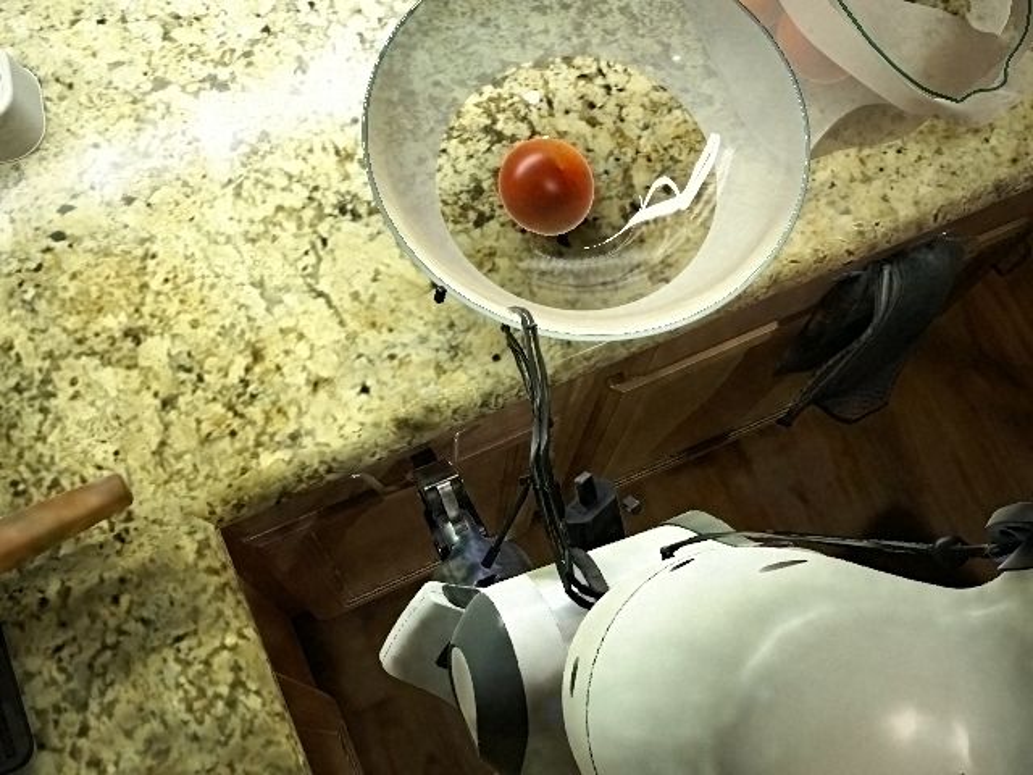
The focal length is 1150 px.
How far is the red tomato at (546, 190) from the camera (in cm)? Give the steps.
Actual span ≈ 6.7 cm
Edges: (546, 137), (546, 235)
Span in the image = 235 - 137 = 98 px
Distance = focal length × actual span / span in the image = 1150 × 6.7 / 98 = 78.6 cm
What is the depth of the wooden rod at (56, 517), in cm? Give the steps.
Actual span ≈ 2.8 cm
Edges: (47, 499), (69, 539)
Span in the image = √((69 - 47)² + (539 - 499)²) = 46 px
Distance = focal length × actual span / span in the image = 1150 × 2.8 / 46 = 70.0 cm
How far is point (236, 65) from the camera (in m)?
0.868
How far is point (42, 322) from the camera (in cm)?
79.9
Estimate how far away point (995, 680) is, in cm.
28.8
